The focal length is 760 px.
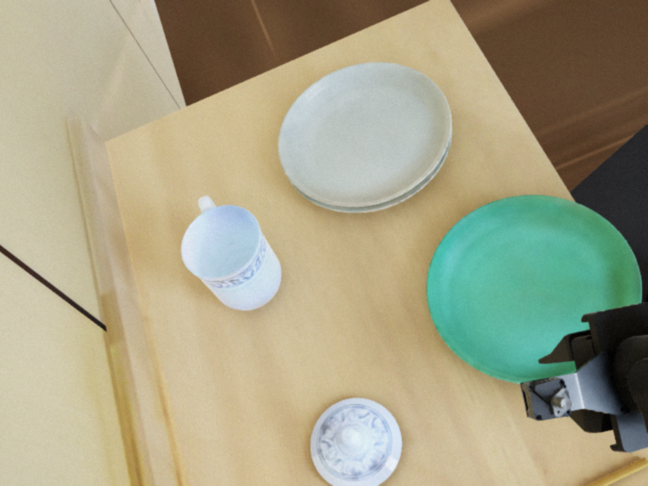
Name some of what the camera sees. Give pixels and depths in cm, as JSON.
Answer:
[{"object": "off-white plate", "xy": [372, 135], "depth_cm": 87.9}, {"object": "white patterned mug lid", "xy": [347, 427], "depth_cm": 70.1}, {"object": "single chopstick", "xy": [618, 472], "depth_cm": 66.4}]

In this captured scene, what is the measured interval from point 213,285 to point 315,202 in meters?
0.159

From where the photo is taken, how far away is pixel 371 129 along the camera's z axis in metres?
0.883

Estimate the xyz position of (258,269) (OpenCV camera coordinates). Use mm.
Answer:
(-65, 27, 759)

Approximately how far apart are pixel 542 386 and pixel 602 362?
6.2 cm

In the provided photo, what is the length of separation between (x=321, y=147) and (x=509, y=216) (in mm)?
233

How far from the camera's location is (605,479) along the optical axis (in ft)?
2.177

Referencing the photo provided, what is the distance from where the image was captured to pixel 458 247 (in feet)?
2.585

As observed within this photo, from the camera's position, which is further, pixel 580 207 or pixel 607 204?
pixel 607 204

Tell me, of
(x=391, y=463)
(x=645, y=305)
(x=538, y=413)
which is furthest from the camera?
(x=391, y=463)

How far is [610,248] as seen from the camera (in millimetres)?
748

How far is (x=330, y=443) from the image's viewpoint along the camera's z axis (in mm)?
722

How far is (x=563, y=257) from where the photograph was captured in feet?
2.513

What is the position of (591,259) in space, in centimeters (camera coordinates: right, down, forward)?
(26.3, 1.6, 75.6)

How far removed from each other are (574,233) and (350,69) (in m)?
0.324

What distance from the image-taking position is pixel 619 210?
4.337ft

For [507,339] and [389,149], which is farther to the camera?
[389,149]

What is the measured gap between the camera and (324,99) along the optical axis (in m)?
0.912
